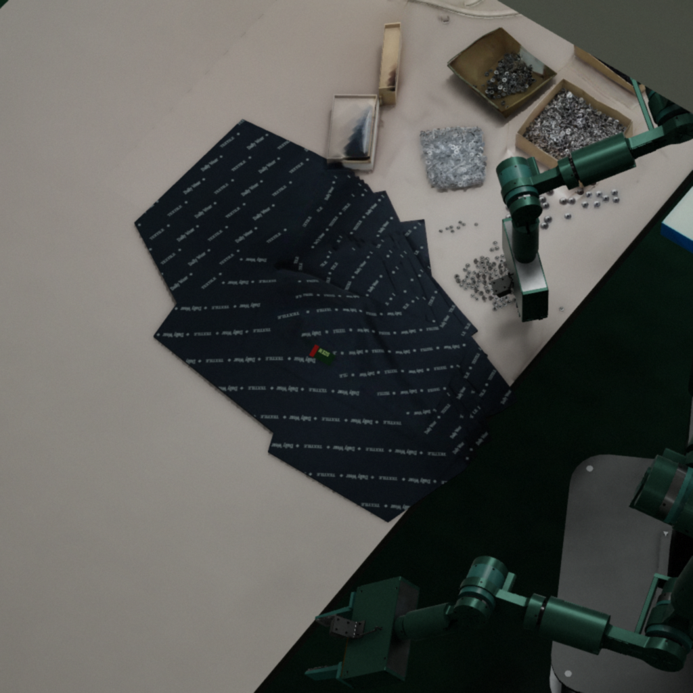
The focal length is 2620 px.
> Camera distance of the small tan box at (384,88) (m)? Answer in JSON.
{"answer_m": 4.62}
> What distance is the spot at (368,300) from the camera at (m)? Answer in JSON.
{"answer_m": 4.44}
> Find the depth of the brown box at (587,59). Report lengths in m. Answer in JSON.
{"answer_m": 4.67}
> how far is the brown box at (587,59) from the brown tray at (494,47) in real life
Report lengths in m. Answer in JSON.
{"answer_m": 0.17}
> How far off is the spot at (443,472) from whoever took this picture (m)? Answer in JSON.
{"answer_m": 4.29}
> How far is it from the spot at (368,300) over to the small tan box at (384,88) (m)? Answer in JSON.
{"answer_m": 0.42}
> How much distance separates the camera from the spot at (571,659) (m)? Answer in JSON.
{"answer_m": 4.53}
